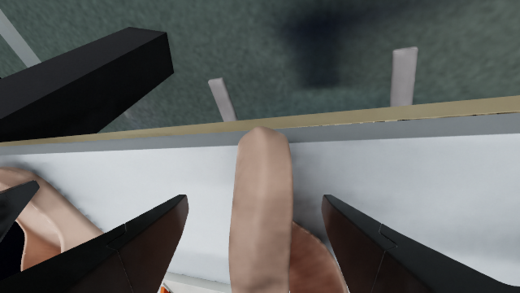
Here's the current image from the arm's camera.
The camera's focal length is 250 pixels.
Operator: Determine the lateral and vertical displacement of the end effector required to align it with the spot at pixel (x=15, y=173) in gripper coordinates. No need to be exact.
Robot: It's 27 centimetres left and 7 centimetres down in the gripper's frame.
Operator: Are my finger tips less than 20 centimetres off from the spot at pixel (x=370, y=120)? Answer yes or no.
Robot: Yes
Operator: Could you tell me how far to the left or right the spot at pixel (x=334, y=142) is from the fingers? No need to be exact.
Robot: About 5 centimetres right, I think.
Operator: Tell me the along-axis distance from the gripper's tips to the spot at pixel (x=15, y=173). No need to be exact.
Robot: Around 13 centimetres to go.
